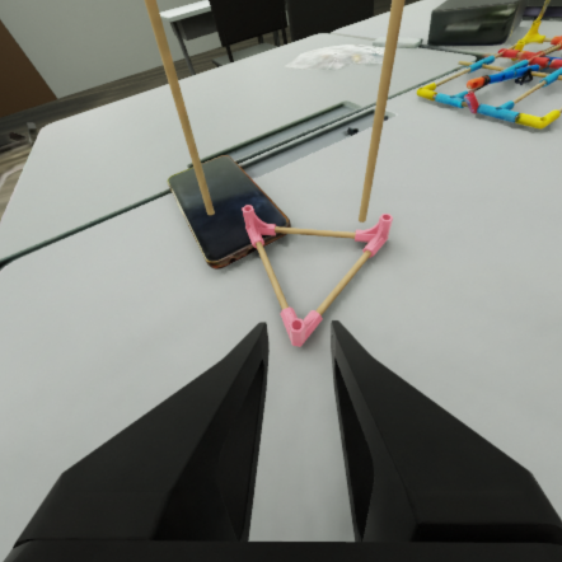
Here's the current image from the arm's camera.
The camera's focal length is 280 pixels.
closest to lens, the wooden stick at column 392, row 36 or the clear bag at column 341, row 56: The wooden stick
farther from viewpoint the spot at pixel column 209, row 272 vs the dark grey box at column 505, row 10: The dark grey box at column 505, row 10
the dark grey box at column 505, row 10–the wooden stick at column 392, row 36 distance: 20in
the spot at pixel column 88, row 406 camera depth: 7in
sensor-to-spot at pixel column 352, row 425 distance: 4in
